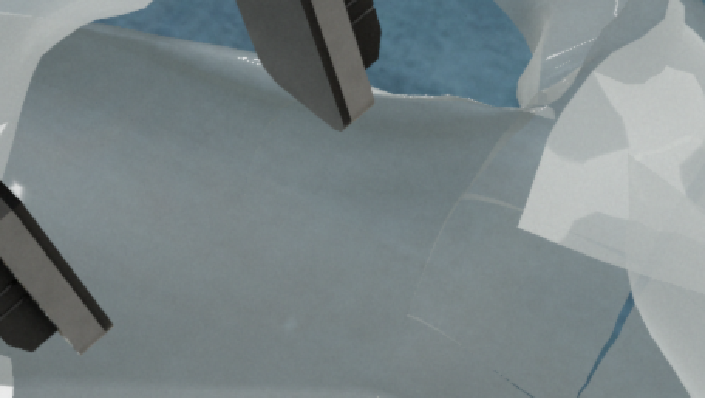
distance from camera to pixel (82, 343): 8.7 inches.
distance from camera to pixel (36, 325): 8.6 inches.
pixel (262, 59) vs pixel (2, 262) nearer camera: Pixel (2, 262).
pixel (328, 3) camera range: 8.5 inches.
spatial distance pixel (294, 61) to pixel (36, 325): 2.2 inches.
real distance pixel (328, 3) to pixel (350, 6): 0.4 inches.
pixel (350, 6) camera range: 8.9 inches.
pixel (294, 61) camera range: 9.1 inches.
